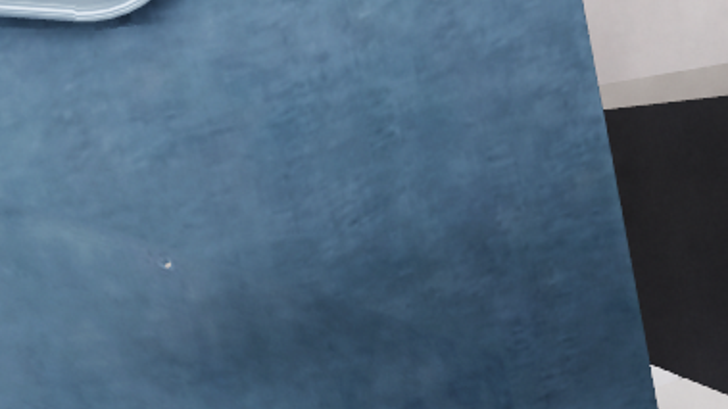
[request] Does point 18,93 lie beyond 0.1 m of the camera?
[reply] Yes.
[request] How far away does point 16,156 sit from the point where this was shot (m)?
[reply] 0.21
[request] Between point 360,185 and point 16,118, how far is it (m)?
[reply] 0.11
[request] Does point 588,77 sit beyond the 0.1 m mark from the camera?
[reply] Yes.
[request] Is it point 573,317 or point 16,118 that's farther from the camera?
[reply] point 573,317
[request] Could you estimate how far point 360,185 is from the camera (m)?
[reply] 0.24
